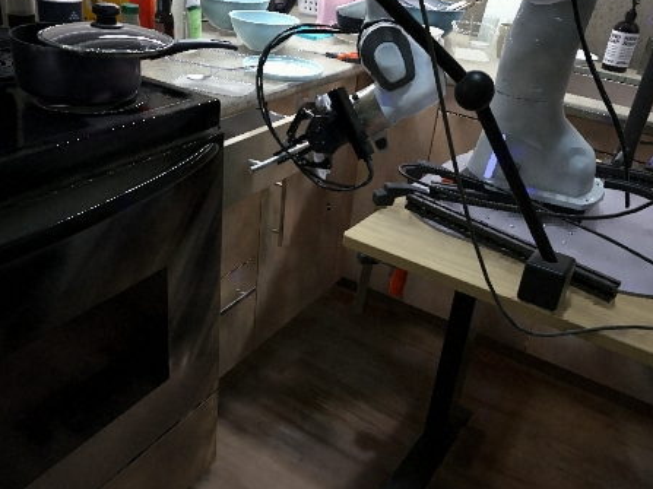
1. The spot at pixel x=596, y=136 or the dark saucepan located at x=110, y=75: which one is nearer the camera?
The dark saucepan located at x=110, y=75.
2. What is the distance between the camera and the round disc located at x=281, y=69?
Approx. 4.8 ft.
3. Where along the depth axis is the glass lid located at x=108, y=40, counting from the camera?
Approx. 2.9 ft.
4. Which is farther away in this picture, the spot at pixel x=495, y=403 or the spot at pixel x=133, y=445?
The spot at pixel x=495, y=403.
5. Which is nearer to the camera, would you say: the spot at pixel x=196, y=372 or the spot at pixel x=339, y=235?
The spot at pixel x=196, y=372.
6. Is it the spot at pixel x=215, y=348 or the spot at pixel x=434, y=22 that's closer to the camera?
The spot at pixel x=215, y=348.
